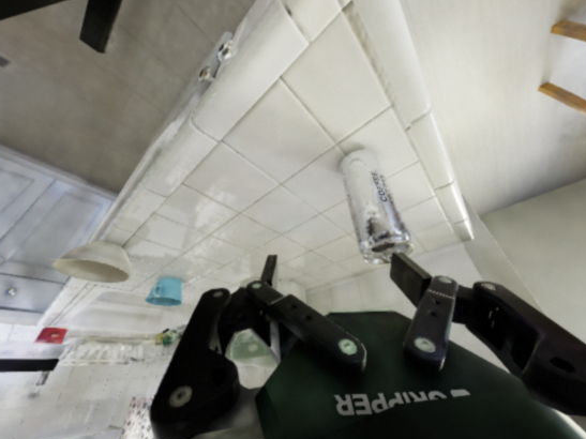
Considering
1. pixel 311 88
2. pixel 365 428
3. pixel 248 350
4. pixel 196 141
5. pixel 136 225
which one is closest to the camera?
pixel 365 428

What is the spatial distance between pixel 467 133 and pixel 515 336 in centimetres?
168.2

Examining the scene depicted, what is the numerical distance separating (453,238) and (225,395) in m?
0.63

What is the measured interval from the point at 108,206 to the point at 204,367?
1934mm

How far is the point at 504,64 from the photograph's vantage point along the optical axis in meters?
1.00

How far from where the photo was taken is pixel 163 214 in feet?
1.35

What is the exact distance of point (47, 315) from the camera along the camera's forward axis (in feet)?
3.04

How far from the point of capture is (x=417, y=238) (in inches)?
20.18

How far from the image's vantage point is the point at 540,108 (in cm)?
117.2

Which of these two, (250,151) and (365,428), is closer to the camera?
(365,428)

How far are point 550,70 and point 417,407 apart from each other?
70.55 inches

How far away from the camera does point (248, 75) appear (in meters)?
0.22

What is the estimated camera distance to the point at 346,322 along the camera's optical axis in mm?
87

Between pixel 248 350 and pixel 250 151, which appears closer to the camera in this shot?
pixel 250 151

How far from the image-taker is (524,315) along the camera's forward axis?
8.2cm

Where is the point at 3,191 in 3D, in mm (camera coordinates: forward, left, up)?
(1198, 1560, 151)

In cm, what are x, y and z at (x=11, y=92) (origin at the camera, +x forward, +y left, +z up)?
(107.6, 136.0, 61.3)
